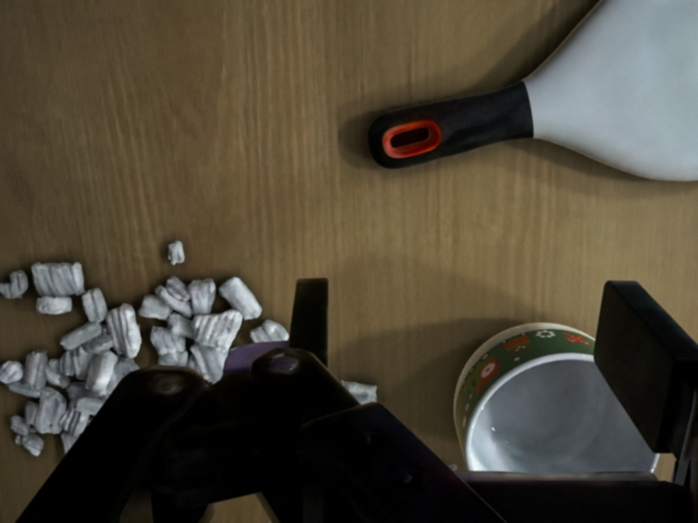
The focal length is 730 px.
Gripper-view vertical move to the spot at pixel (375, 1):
up
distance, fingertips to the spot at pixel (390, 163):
30 cm
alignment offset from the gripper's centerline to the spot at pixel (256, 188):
8 cm to the left and 7 cm down
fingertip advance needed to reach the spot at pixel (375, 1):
33 cm
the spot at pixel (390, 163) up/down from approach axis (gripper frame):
4 cm down
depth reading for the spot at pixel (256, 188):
49 cm
